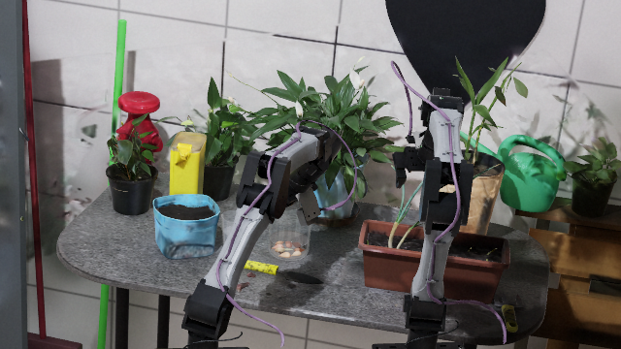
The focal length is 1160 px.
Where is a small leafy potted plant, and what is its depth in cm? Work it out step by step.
Pixel: (587, 180)
Edge pixels: (587, 145), (603, 215)
Span in the image = sqrt((603 - 587)**2 + (215 - 145)**2) = 72 px
Real span ~ 19.2 cm
Depth = focal length * real span / span in the image = 1160 * 19.2 / 72 = 309.3 cm
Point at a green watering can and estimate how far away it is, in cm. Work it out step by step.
Pixel: (539, 175)
Edge pixels: (511, 134), (547, 210)
Span in the image = sqrt((547 - 511)**2 + (210 - 134)**2) = 84 px
Real span ~ 22.5 cm
Depth = focal length * real span / span in the image = 1160 * 22.5 / 84 = 310.7 cm
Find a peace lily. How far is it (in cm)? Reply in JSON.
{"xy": [335, 109], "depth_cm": 295.8}
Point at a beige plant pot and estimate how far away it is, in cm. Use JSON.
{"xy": [480, 214], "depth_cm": 294.8}
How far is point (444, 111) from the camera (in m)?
2.343
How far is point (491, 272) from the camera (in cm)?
268.6
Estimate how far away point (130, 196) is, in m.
2.971
